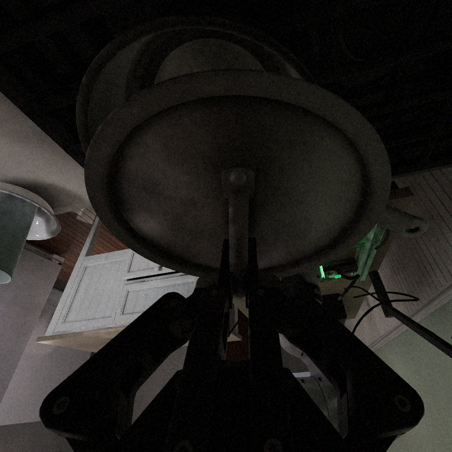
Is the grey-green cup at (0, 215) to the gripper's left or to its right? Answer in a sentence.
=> To line up with the grey-green cup at (0, 215), the gripper must shift left.
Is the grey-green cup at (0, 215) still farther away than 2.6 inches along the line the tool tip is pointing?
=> yes
